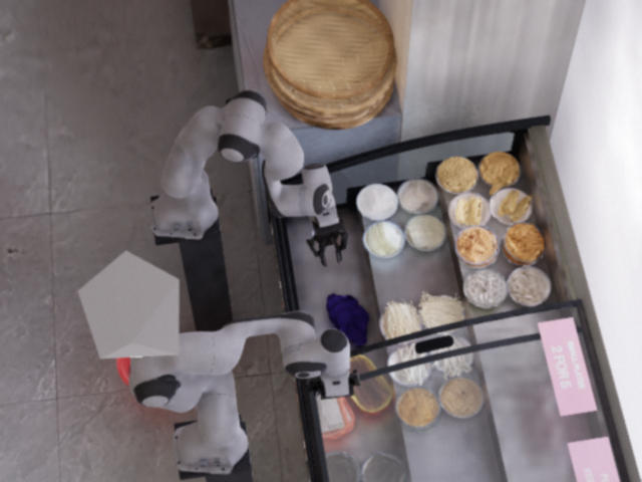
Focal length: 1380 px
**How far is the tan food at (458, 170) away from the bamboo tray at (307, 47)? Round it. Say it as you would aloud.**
sixty-eight centimetres

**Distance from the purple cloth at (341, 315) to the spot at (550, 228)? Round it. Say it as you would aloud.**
seventy-three centimetres

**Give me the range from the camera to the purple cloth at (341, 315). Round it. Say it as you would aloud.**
four hundred fifty centimetres

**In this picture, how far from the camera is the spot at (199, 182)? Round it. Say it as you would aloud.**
four hundred twenty-one centimetres

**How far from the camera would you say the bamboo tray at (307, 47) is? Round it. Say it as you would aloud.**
four hundred seventy-two centimetres

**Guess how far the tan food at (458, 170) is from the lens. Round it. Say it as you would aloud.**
four hundred fifty-three centimetres

